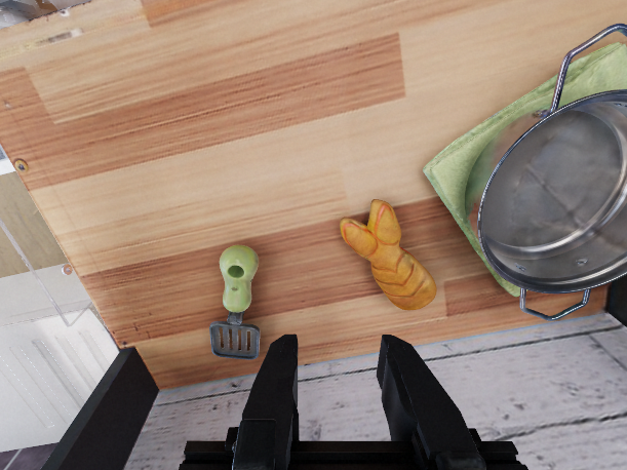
how far away is the silver metal container at (586, 222) from the camera in this shot
(Unit: centimetres) Answer in JSON. -> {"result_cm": 19.8}
Any idea how far the silver metal container at (586, 222) is from the point at (419, 130), in centimetres? Answer in JSON. -> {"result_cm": 11.4}
quick q: the point at (540, 255) under 10cm from the cam? Answer in JSON. -> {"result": false}
